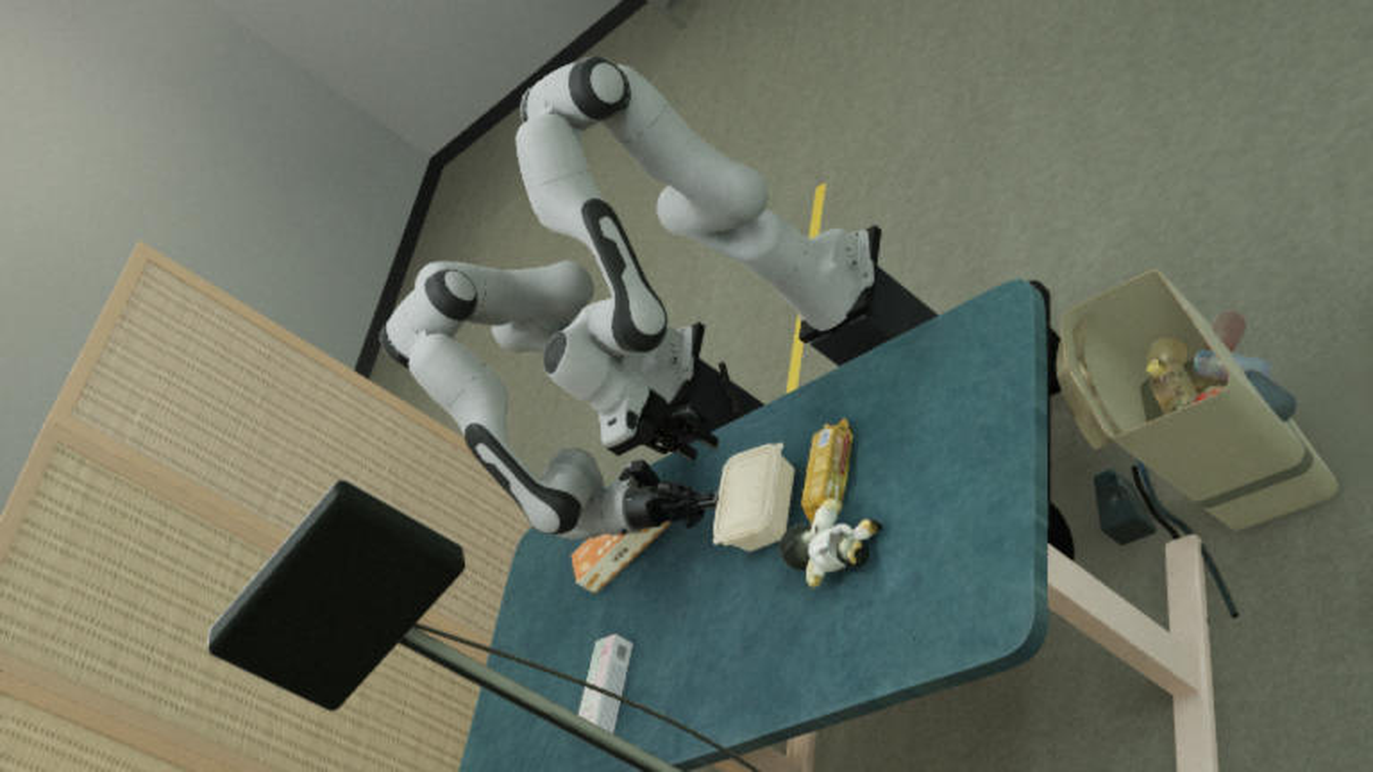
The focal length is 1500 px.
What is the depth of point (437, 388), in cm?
266.7
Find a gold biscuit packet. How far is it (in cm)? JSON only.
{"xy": [825, 453], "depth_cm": 255.6}
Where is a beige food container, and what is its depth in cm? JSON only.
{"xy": [769, 531], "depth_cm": 258.9}
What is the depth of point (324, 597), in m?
1.437
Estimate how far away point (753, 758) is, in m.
3.286
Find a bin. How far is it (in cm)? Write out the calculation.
Position in the image: (1255, 474)
Opposite edges: (1122, 284), (1245, 528)
Apparent size = √((1245 − 1122)² + (528 − 284)²) = 273 px
Actual size ≈ 51.4 cm
Distance from the camera = focal length × actual size / apparent size = 1500 × 51.4 / 273 = 282.4 cm
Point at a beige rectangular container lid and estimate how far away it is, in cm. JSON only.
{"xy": [746, 506], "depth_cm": 261.8}
